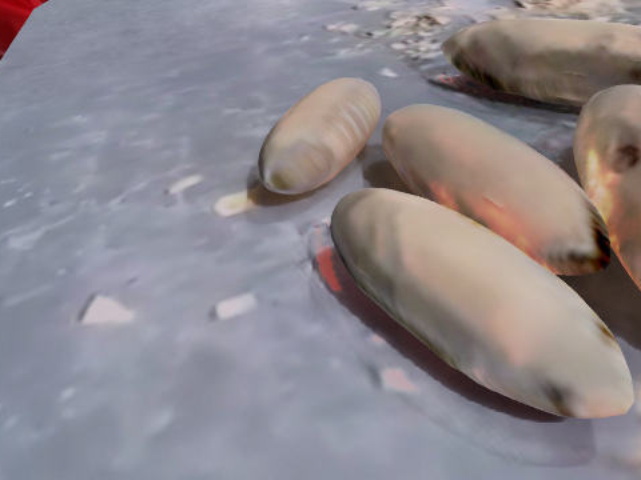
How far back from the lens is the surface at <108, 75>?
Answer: That's 24.6 centimetres.
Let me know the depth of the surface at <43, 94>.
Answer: Roughly 23.8 centimetres from the viewpoint.
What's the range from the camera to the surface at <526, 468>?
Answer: Maybe 9.0 centimetres.
